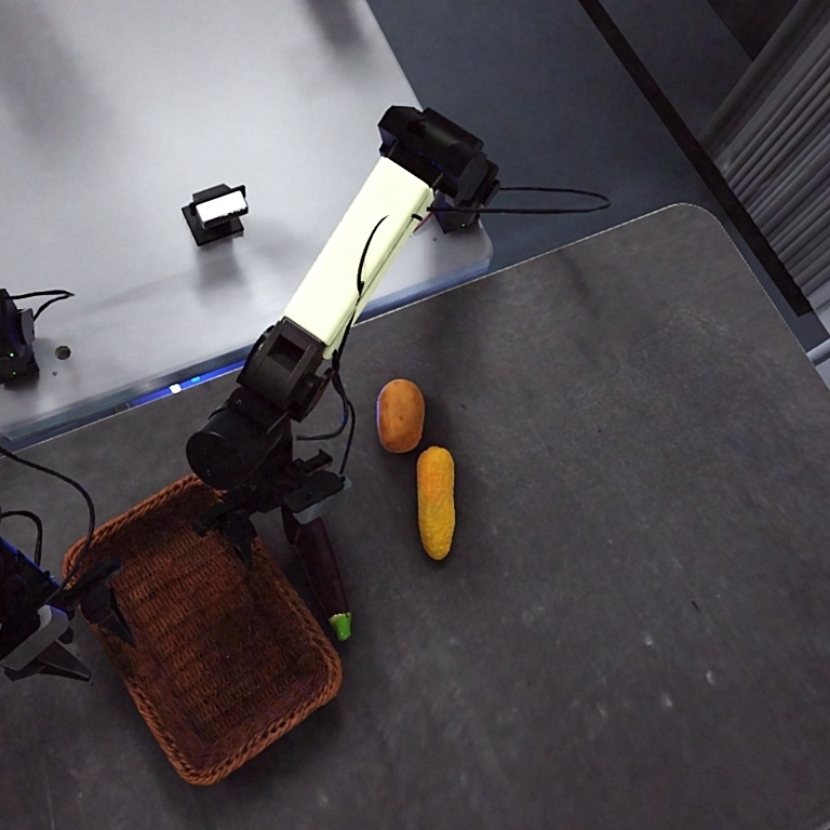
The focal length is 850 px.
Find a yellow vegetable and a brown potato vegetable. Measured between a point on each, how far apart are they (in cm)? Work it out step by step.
Yellow vegetable: pixel (437, 499), depth ≈ 100.1 cm
Brown potato vegetable: pixel (398, 437), depth ≈ 100.9 cm
Offset in the image plane ≈ 8.6 cm
Depth offset = 100.9 - 100.1 = 0.8 cm
Distance = sqrt(offset in the image plane^2 + depth offset^2) = sqrt(8.6^2 + 0.8^2) = 8.6 cm
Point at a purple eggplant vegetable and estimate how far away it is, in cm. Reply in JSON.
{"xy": [337, 606], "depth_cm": 95.2}
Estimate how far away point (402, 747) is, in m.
0.941
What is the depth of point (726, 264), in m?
1.208
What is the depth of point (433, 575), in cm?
101.0
